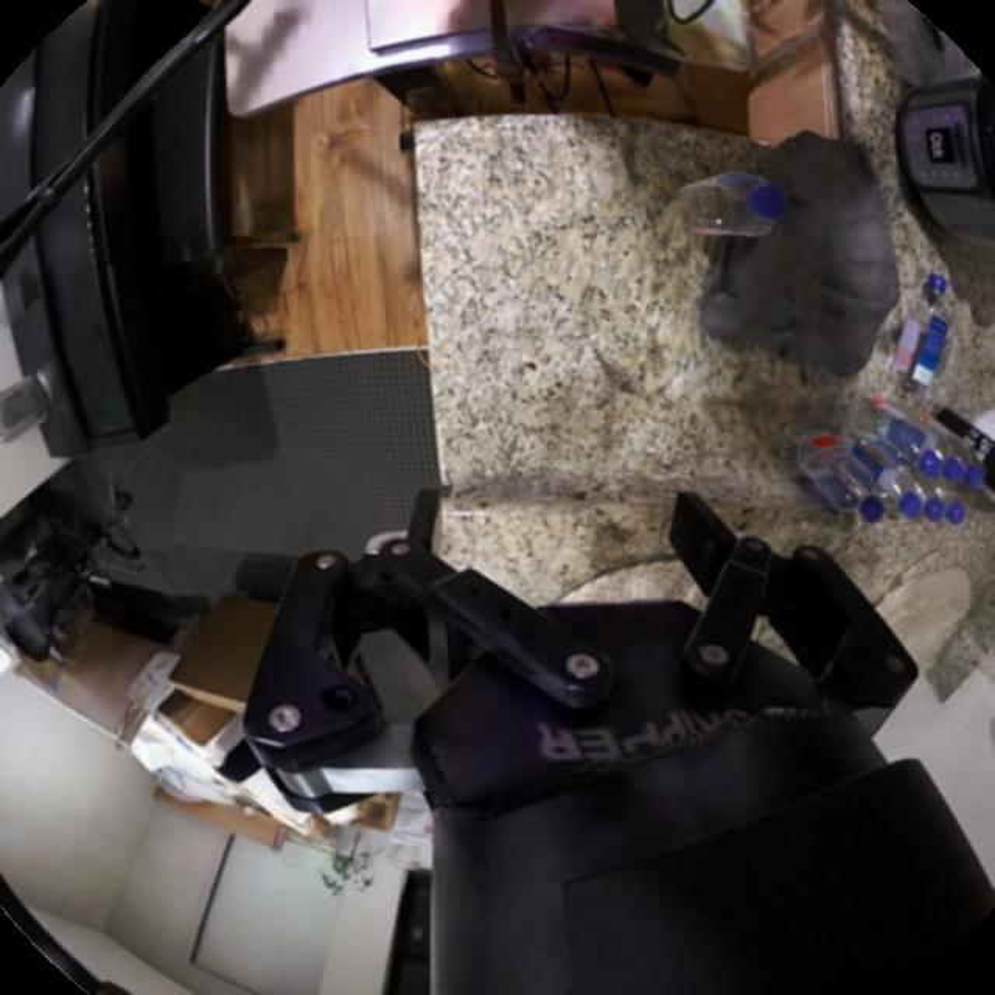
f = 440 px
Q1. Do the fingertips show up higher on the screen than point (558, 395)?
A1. no

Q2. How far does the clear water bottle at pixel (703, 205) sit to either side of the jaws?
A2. right by 7.5 inches

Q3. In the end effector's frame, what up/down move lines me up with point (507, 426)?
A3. down by 3.8 inches

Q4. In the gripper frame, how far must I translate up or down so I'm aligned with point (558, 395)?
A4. down by 2.0 inches

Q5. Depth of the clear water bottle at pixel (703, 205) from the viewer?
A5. 13.3 inches

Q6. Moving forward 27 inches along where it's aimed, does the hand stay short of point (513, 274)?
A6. no

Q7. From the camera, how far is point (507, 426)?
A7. 23.1 inches

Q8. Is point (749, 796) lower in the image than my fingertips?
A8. yes

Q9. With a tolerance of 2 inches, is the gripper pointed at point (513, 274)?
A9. no

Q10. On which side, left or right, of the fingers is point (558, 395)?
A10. right

